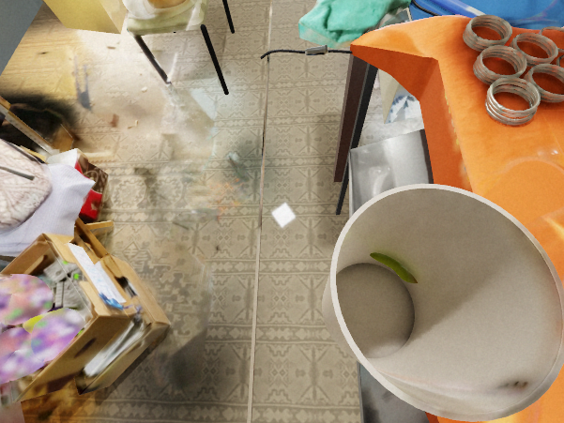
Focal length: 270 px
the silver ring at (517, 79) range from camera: 20.7 centimetres
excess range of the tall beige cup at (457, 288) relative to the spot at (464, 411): 6.6 centimetres
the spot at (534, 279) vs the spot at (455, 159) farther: the spot at (455, 159)
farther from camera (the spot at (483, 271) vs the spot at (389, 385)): the spot at (483, 271)
